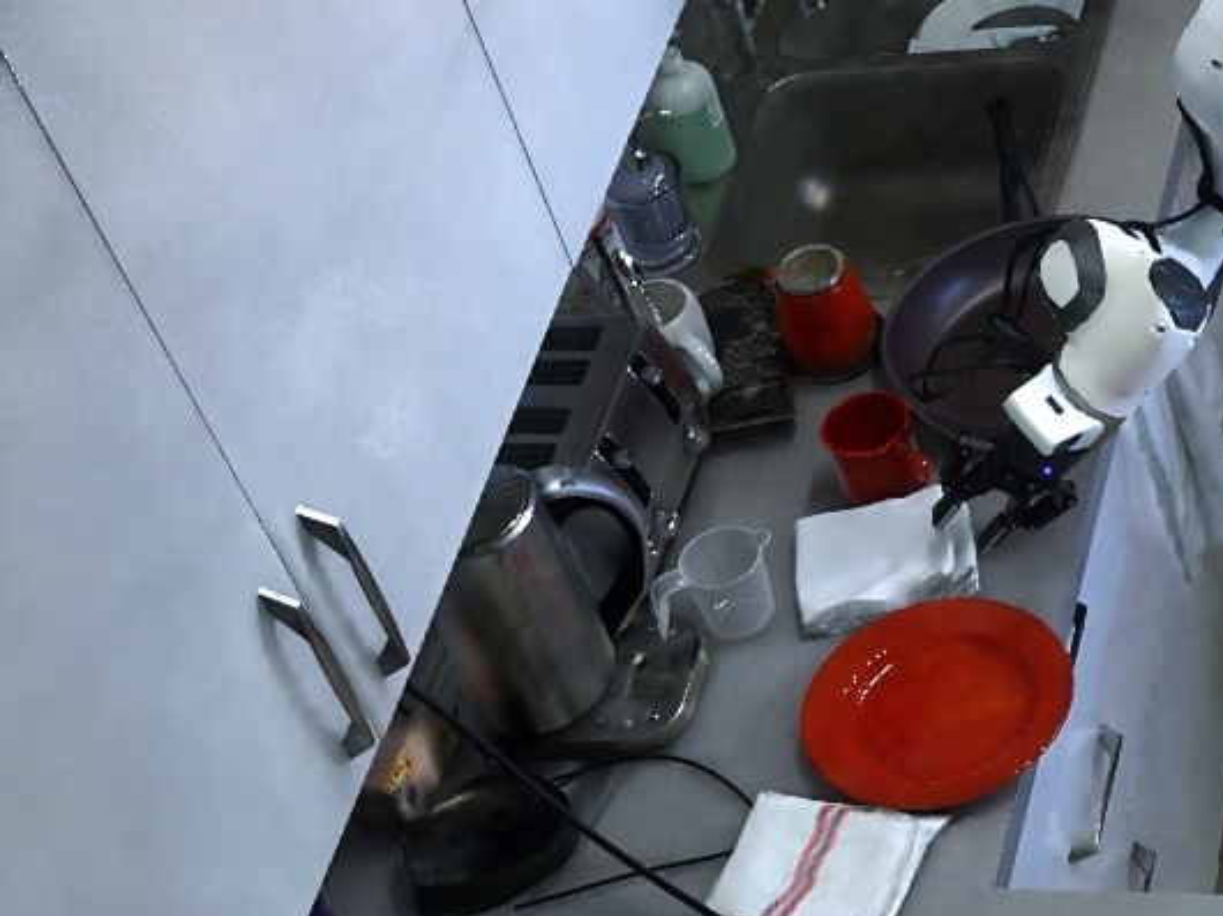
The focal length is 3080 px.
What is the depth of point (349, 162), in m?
2.264
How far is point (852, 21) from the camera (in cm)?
388.4
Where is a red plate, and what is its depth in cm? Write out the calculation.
Position in the image: (931, 709)
Edges: (805, 747), (1070, 659)
Apparent span = sqrt((1070 - 805)**2 + (747 - 659)**2) = 279 px
Physical span ~ 25.6 cm
Distance = focal length * physical span / apparent span = 3080 * 25.6 / 279 = 282.6 cm
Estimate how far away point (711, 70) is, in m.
3.638
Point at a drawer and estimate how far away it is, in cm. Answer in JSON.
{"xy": [1168, 836], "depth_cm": 346.0}
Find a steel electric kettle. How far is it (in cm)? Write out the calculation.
Position in the image: (511, 679)
Edges: (490, 728), (588, 471)
Apparent span = sqrt((588 - 490)**2 + (728 - 471)**2) = 275 px
Physical span ~ 27.1 cm
Distance = focal length * physical span / apparent span = 3080 * 27.1 / 275 = 303.5 cm
